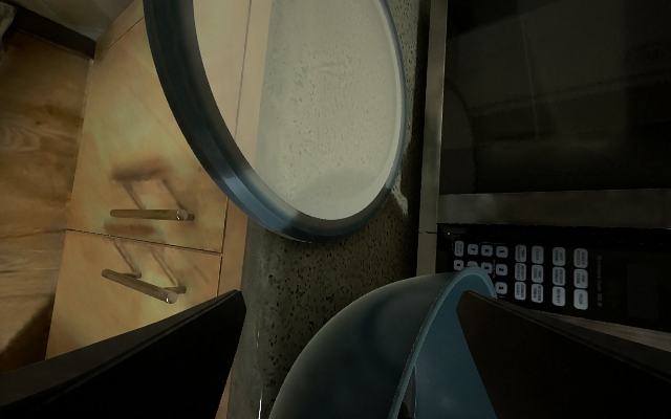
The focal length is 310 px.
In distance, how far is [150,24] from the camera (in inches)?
6.37

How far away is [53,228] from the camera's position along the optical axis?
30.86 inches

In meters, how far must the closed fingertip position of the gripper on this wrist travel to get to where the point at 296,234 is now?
0.137

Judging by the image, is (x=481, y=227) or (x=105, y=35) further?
(x=105, y=35)

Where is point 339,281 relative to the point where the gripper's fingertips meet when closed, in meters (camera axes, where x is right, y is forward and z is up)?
(-0.002, 0.198, -0.040)

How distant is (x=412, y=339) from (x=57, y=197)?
984mm

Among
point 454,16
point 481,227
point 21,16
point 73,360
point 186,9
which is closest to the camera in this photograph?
point 73,360

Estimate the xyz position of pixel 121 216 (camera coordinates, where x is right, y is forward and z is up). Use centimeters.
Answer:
(-29.3, 42.4, -0.9)

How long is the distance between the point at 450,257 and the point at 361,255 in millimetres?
112

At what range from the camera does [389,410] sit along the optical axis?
0.436ft

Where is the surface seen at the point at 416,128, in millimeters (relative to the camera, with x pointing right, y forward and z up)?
(119, 453, 119)

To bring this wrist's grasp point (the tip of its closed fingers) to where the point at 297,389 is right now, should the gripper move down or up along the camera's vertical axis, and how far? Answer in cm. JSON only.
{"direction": "down", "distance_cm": 7.4}

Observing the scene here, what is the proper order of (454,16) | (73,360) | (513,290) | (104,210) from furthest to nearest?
(104,210)
(454,16)
(513,290)
(73,360)

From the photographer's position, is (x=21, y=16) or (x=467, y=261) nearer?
(x=467, y=261)

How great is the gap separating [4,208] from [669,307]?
3.737 ft

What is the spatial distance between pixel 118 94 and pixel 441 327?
2.284ft

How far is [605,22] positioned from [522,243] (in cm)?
23.1

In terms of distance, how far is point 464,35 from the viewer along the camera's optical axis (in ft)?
1.279

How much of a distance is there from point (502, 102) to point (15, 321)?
108.8cm

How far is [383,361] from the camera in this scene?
153 millimetres

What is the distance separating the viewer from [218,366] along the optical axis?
85 millimetres

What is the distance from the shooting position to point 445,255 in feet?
1.212

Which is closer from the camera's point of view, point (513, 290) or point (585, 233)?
point (585, 233)

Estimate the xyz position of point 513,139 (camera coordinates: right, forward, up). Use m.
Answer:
(0.195, 0.341, 0.077)

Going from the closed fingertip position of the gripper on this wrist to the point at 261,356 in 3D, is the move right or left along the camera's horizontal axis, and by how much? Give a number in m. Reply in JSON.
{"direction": "left", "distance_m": 0.061}

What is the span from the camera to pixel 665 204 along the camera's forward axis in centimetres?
23.8

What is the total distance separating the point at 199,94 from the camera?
17.4cm
